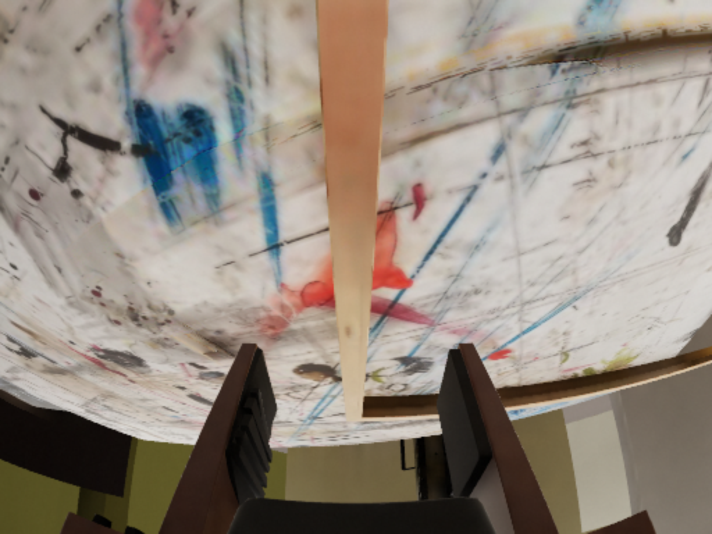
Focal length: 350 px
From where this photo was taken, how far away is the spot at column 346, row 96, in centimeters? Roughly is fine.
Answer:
6 cm or so.
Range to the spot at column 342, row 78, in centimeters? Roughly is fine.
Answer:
Somewhere near 6 cm.
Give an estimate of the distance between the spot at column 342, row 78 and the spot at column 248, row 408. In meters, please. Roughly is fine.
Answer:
~0.07 m
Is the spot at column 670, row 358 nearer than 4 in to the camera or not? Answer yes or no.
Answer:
no
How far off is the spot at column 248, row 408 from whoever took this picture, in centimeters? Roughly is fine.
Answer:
Estimated at 7 cm.
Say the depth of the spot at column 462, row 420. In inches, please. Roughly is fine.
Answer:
It's 3 in away.
